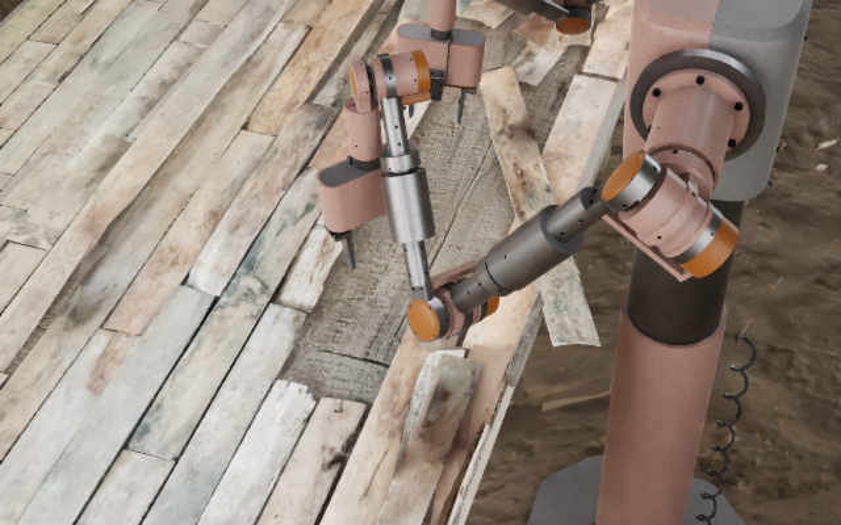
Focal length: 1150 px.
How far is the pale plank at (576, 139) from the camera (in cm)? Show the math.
Physical size ≈ 8.3 cm
Edges: (552, 130), (592, 146)
Size in pixels = sqrt((592 - 552)^2 + (146 - 130)^2) = 43 px
Depth = focal length * physical size / size in pixels = 1150 * 8.3 / 43 = 222.0 cm
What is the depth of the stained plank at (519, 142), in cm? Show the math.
Physical size ≈ 7.3 cm
Edges: (496, 149), (534, 138)
Size in pixels = sqrt((534 - 496)^2 + (149 - 138)^2) = 40 px
Depth = focal length * physical size / size in pixels = 1150 * 7.3 / 40 = 209.9 cm
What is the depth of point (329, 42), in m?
2.39
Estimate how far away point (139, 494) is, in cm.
163.9
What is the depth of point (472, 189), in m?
2.08
